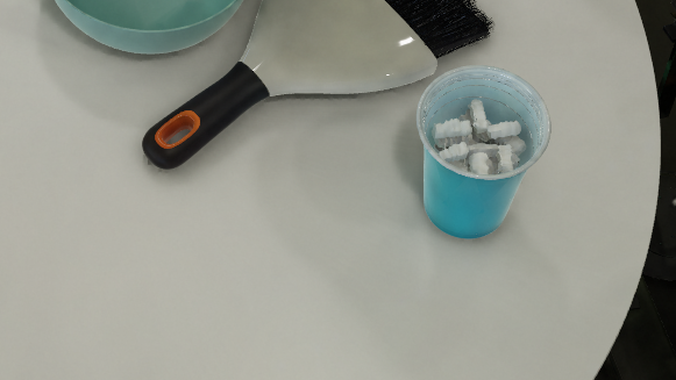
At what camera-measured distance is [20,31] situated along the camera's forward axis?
83.52 inches

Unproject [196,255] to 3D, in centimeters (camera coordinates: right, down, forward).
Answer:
(-10.5, 4.8, 203.3)

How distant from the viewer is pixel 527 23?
7.104ft

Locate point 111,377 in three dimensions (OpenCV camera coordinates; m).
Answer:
(-0.162, 0.134, 1.976)

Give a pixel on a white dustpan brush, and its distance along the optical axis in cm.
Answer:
[363,16], 211.5 cm

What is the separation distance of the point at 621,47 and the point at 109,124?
40.7 centimetres

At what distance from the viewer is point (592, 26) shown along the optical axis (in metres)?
2.169

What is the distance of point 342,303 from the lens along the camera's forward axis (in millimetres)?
2023

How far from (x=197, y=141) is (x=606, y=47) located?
0.340 meters

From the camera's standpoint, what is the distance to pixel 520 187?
82.17 inches

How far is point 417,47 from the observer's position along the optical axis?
6.926ft

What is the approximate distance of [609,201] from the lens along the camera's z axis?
2087 millimetres

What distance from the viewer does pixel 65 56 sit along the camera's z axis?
2113 millimetres
